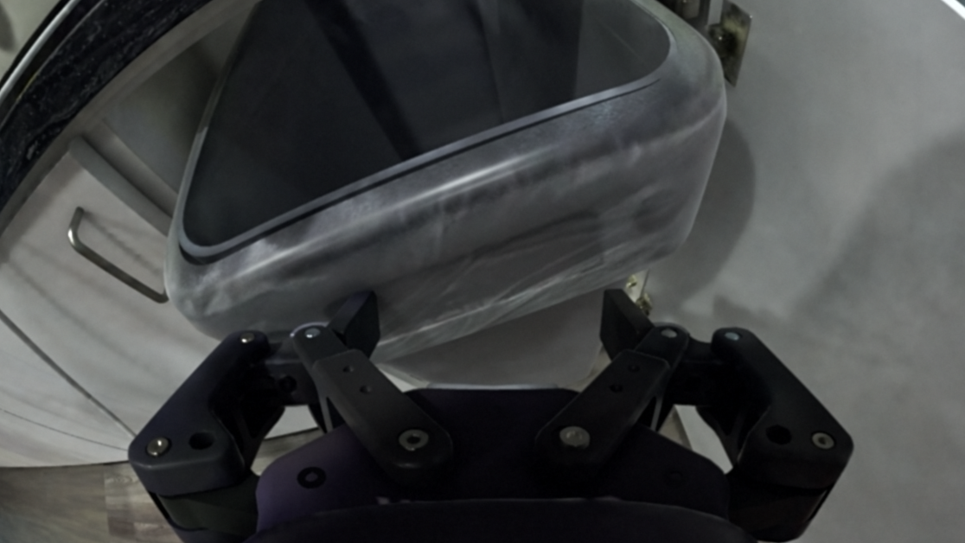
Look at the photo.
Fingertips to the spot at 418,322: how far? 3.7 centimeters
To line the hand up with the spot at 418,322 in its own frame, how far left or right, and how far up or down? 3.2 centimeters to the left, 1.4 centimeters down
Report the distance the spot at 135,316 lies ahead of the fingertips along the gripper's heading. 10.9 centimeters
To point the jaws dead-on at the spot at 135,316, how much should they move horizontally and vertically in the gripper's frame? 35.2 centimeters to the left, 8.1 centimeters down
